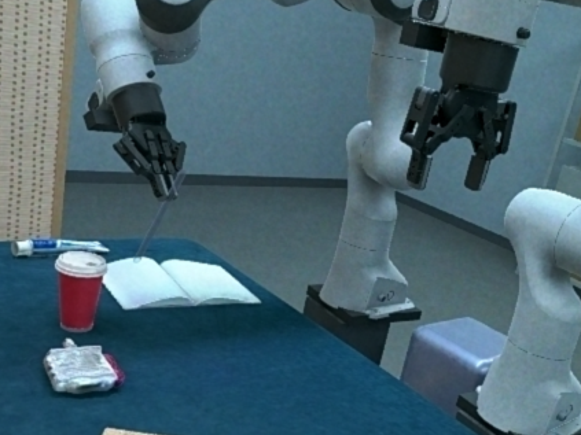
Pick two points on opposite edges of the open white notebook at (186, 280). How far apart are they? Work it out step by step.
Real size ≈ 28.7 cm
Edges: (104, 284), (234, 278)
Size in the image = √((234 - 104)² + (284 - 278)²) = 130 px
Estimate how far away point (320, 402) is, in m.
1.183
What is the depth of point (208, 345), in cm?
128.6
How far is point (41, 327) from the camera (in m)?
1.210
